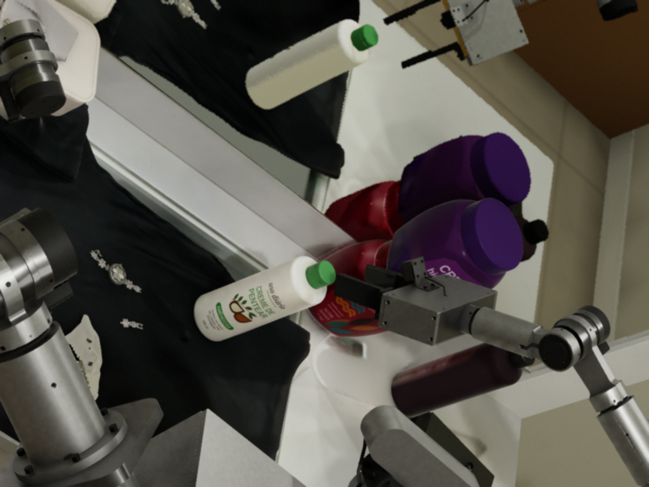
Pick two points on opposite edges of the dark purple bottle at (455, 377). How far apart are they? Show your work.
Physical span ≈ 6.9 cm
Endpoints: (448, 355), (463, 400)
Apparent span = √((463 − 448)² + (400 − 355)²) = 47 px
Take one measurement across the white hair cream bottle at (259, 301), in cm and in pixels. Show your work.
Physical span ≈ 6.6 cm
Endpoints: (249, 275), (268, 322)
Apparent span = √((268 − 249)² + (322 − 275)²) = 51 px
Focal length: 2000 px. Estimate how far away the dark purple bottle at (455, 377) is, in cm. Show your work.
Distance from the camera = focal length × physical span / apparent span = 2000 × 6.9 / 47 = 293.6 cm
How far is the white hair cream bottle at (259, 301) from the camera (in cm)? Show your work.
Distance from the camera = focal length × physical span / apparent span = 2000 × 6.6 / 51 = 258.8 cm
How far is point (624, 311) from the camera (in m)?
2.90
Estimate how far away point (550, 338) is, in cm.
240.0
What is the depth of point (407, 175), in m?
2.71
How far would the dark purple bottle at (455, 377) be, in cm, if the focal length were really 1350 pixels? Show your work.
Distance from the camera = focal length × physical span / apparent span = 1350 × 6.9 / 47 = 198.2 cm
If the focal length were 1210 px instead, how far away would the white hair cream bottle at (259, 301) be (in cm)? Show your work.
Distance from the camera = focal length × physical span / apparent span = 1210 × 6.6 / 51 = 156.6 cm
